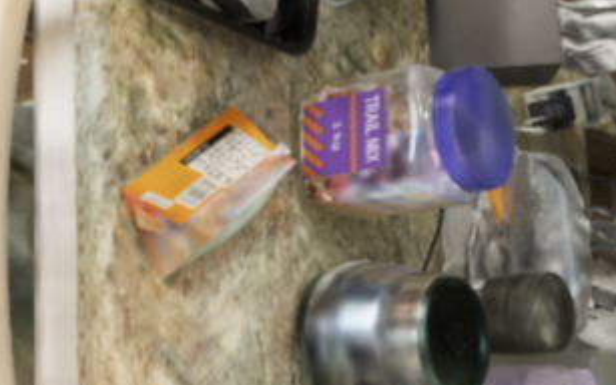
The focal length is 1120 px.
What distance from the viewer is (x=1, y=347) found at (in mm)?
687

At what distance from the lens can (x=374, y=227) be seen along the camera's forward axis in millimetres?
1151

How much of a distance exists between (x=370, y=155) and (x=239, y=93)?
130 millimetres

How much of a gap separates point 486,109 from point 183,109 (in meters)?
0.272

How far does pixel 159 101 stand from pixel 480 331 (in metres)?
0.376

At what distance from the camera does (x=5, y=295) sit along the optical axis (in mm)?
694

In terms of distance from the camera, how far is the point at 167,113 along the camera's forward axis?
0.935m

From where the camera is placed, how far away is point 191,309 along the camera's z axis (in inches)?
36.54

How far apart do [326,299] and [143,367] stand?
0.686 feet

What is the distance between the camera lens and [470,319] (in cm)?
105.1

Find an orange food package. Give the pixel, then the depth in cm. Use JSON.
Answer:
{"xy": [197, 205], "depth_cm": 89.7}

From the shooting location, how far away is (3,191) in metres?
0.702

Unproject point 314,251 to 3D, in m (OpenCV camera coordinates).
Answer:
(0.006, 0.056, 1.067)

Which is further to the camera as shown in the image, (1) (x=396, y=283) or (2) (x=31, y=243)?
(2) (x=31, y=243)

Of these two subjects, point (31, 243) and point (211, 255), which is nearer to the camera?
point (211, 255)

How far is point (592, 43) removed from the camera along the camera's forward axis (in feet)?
4.390

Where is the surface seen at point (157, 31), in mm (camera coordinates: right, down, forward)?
(-126, -135, 938)

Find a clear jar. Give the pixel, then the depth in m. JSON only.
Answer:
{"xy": [340, 133], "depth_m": 1.030}

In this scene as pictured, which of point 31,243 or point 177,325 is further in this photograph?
point 31,243
